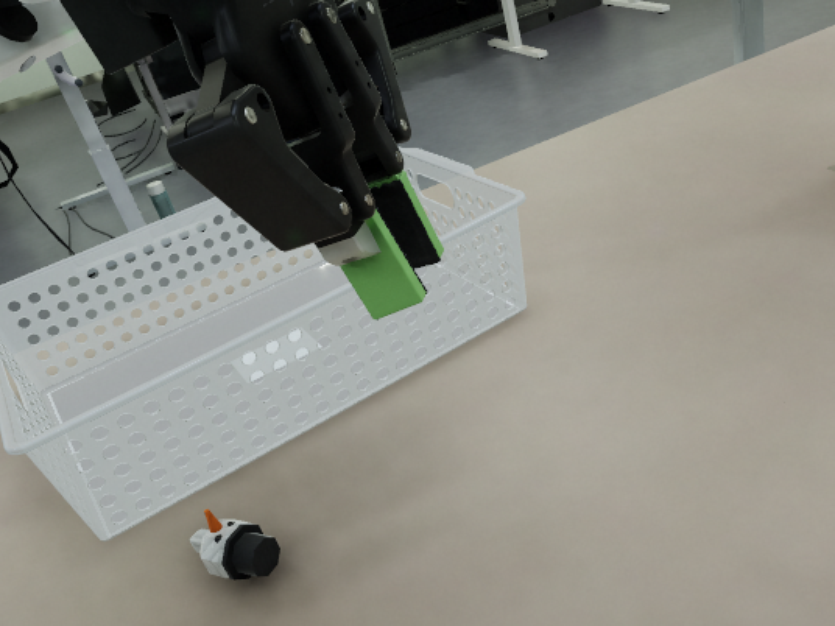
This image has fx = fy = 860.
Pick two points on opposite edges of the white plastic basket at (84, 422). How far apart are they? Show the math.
Physical size ≈ 28.0 cm
Edge pixels: (1, 434), (518, 221)
Size in pixels = sqrt((518 - 1)^2 + (434 - 221)^2) = 559 px
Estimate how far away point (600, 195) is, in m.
0.64
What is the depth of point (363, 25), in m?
0.34
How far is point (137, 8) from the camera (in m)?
0.27
